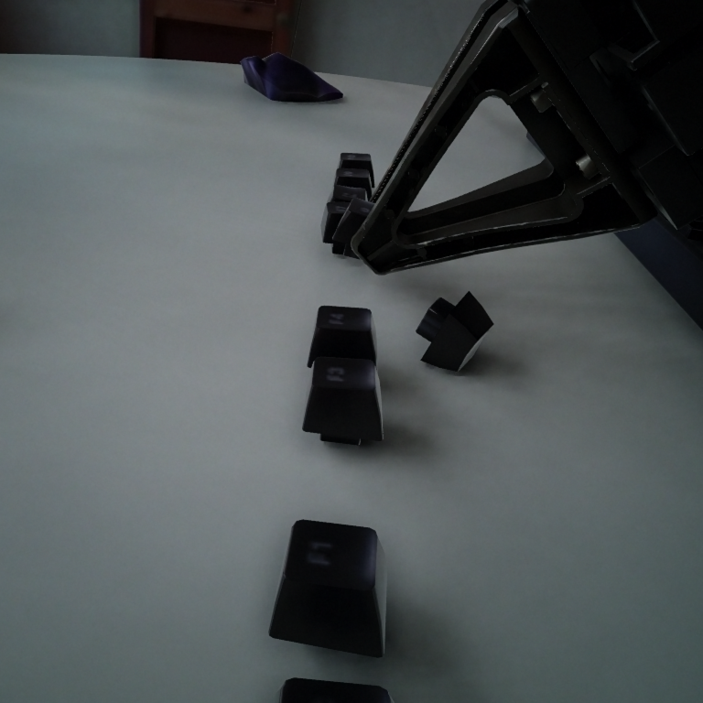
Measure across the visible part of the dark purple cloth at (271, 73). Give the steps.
Real size ≈ 6.5 cm
Endpoints: (242, 59), (325, 101)
Size in the image = √((325 - 242)² + (101 - 59)²) = 93 px
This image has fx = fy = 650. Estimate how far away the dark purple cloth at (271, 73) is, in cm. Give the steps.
Distance = focal length · real size / size in the image = 650 · 6.5 / 93 = 45.4 cm
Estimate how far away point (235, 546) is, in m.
0.119
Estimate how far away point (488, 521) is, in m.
0.131
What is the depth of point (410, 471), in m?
0.141
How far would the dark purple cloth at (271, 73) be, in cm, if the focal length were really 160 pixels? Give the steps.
Distance = focal length · real size / size in the image = 160 · 6.5 / 93 = 11.2 cm
